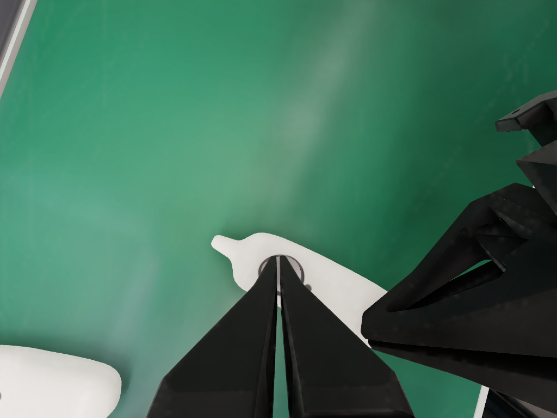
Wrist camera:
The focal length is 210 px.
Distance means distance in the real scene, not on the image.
Straight-line distance, the spot at (357, 305) to the spot at (329, 303): 0.6 inches.
The distance separating the spot at (261, 299) and the spot at (374, 304) is roughly 2.7 inches.
Between the spot at (309, 312) and the spot at (374, 304), the nearer to the camera turns out to be the spot at (309, 312).
The real-world distance between the spot at (78, 380) and the spot at (309, 312) is approximately 5.6 inches.
Of the pair the spot at (261, 299) and the spot at (78, 380), the one farther out is the spot at (78, 380).
The camera sees the spot at (357, 305) at a depth of 4.2 inches.
